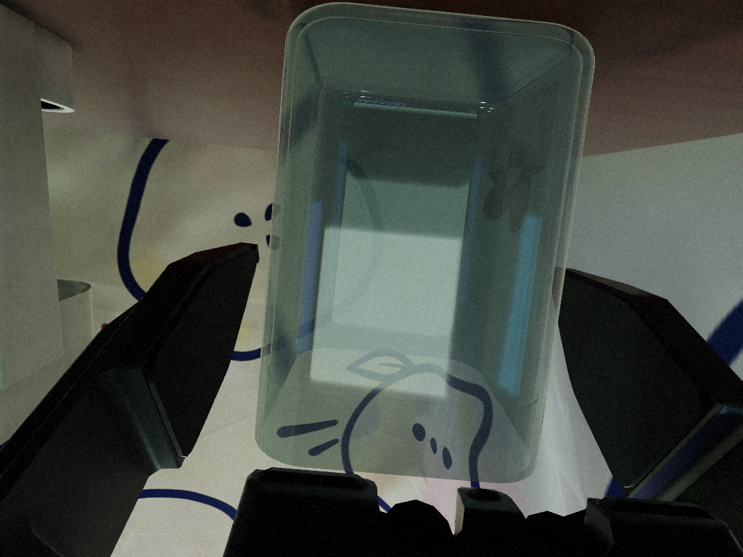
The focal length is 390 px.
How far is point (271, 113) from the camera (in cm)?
20.2
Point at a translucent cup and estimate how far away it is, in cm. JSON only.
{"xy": [476, 206], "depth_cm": 8.0}
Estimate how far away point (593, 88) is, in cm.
11.8
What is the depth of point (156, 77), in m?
0.15
